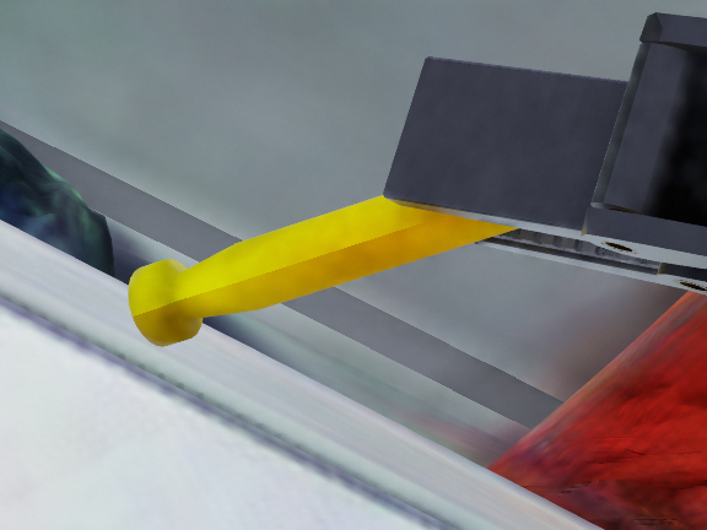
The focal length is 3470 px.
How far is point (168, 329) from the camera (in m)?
0.575
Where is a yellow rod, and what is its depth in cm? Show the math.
Location: (297, 272)
Edges: (307, 219), (329, 288)
Apparent size = √((329 - 307)² + (288 - 219)²) = 72 px
True size ≈ 1.2 cm
Depth = focal length · true size / apparent size = 3470 · 1.2 / 72 = 57.8 cm
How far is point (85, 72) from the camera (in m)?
1.372
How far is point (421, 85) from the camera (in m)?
0.543
